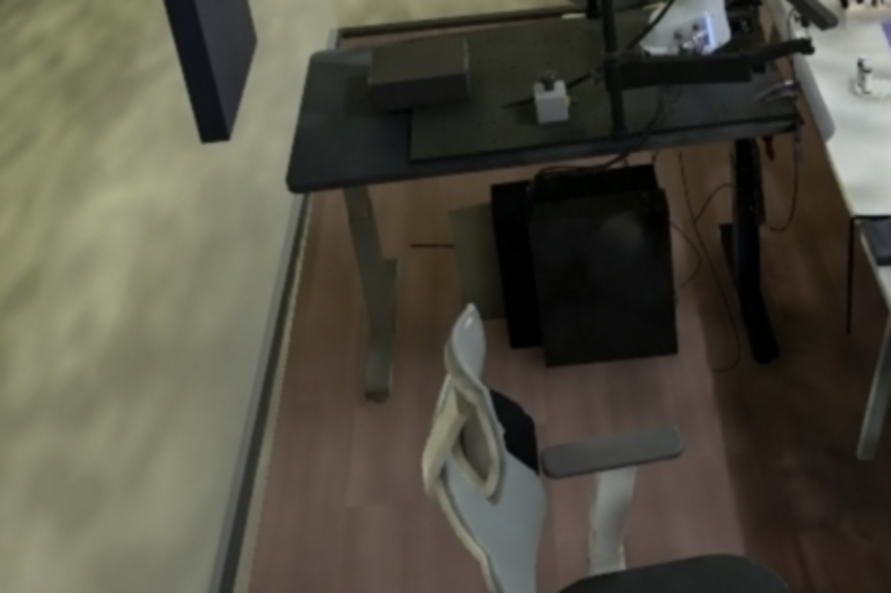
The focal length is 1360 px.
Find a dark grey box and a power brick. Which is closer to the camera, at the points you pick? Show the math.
Dark grey box: at (408, 69), depth ≈ 335.1 cm
Power brick: at (886, 251), depth ≈ 268.0 cm
Compare the depths: 268.0 < 335.1
Closer to the camera: power brick
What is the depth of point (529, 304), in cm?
362.6
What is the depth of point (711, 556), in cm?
250.5
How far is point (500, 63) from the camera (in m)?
3.492
